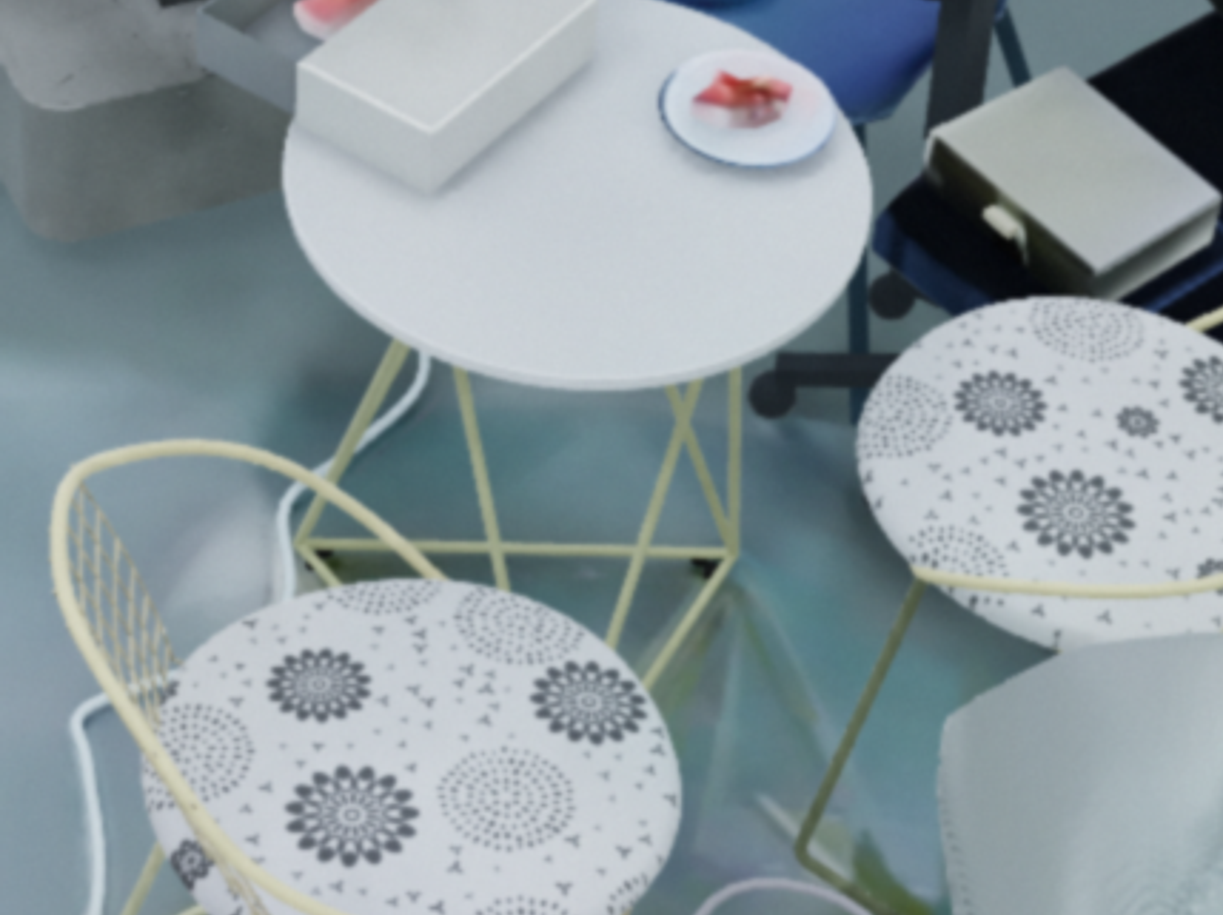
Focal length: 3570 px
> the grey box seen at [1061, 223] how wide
Around 25 cm.
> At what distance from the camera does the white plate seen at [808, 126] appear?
Around 318 cm.
